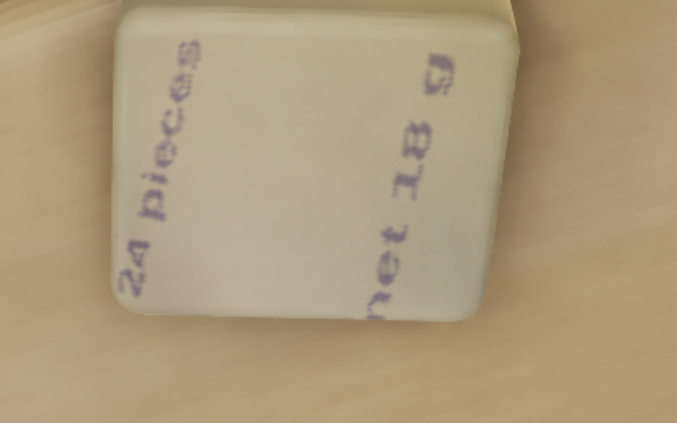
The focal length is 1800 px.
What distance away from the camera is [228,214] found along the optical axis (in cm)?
20.0

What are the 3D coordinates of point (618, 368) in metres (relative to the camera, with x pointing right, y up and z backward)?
(0.037, -0.021, -0.239)

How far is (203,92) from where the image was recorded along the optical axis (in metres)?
0.192

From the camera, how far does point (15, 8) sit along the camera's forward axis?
215mm

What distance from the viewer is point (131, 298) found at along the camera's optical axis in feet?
0.675

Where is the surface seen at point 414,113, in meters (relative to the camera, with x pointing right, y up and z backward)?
(0.008, 0.011, -0.194)

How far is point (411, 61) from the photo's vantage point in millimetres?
191

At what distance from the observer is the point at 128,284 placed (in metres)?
0.205

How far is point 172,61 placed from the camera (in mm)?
190

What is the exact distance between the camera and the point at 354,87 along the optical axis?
192 millimetres

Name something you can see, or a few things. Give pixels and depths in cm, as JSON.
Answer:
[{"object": "small pale box", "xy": [283, 72], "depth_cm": 19.1}]
